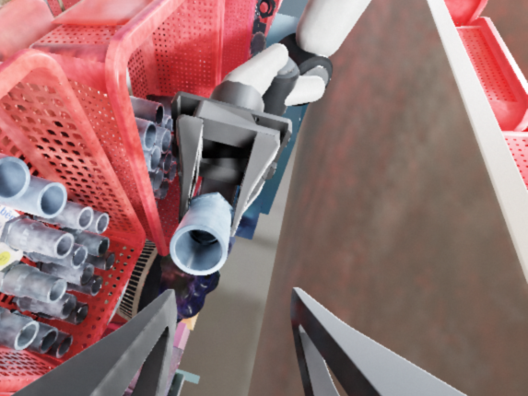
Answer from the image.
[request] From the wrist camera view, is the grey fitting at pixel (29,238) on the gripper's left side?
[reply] Yes.
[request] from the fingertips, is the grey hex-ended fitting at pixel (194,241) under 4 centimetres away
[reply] No.
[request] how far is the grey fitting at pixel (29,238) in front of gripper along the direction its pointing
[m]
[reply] Approx. 0.142 metres.
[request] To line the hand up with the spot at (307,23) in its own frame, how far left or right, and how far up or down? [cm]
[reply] 7.9 centimetres to the right, 14.4 centimetres up.
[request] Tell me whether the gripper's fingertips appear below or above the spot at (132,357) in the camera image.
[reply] Above.
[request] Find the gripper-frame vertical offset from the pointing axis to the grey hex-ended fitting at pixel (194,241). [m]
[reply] 0.015 metres down.
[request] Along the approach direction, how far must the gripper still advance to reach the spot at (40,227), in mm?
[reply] Approx. 154 millimetres.
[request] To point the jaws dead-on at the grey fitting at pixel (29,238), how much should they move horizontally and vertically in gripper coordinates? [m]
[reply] 0.198 metres to the left, 0.050 metres down.
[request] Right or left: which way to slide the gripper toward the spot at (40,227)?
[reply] Left.
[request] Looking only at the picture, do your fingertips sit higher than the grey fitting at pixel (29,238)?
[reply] No.
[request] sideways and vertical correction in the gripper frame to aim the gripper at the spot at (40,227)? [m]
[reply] 0.194 metres to the left, 0.044 metres down.
